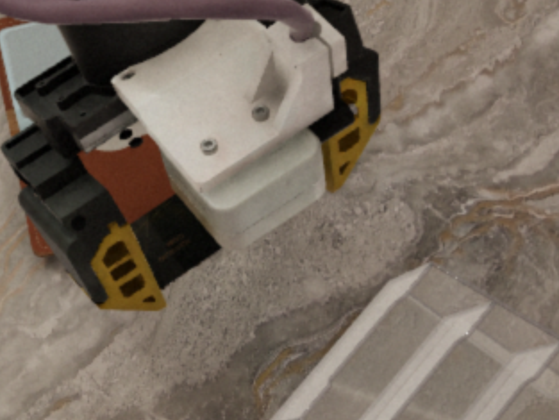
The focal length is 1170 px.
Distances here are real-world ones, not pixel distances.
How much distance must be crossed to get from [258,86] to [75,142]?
0.088m

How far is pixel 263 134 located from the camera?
0.374m

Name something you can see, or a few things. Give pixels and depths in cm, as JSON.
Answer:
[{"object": "clear plastic card rack", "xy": [475, 379], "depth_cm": 53.6}]

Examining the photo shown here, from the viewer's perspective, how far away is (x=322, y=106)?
1.238 ft

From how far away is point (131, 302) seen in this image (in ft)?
1.504

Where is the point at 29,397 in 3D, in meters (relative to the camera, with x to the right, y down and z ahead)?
(-0.119, 0.089, 0.545)

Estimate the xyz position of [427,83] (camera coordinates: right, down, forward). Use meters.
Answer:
(0.076, -0.065, 0.631)

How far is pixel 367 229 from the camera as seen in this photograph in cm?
59.1

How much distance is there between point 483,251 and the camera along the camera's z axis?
58.8 cm

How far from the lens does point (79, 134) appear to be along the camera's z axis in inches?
16.08

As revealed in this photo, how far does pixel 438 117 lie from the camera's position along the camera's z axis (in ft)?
2.041

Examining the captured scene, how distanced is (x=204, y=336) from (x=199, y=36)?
193 mm

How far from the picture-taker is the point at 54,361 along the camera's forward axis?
55.4cm
